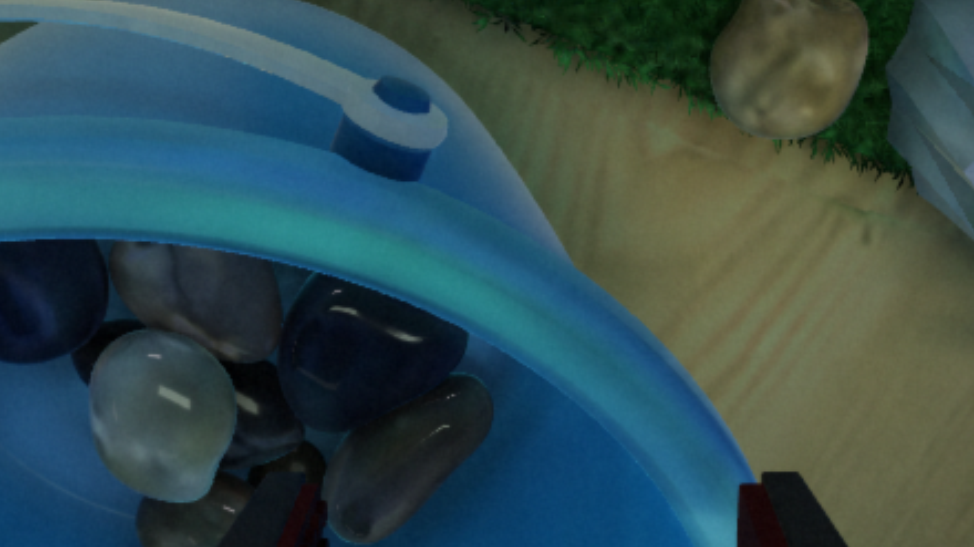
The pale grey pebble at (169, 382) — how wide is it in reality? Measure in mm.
36 mm
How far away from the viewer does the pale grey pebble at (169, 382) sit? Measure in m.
0.330 m
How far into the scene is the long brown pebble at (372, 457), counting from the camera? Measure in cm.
36.2 cm
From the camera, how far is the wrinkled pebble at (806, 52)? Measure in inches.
12.9 in
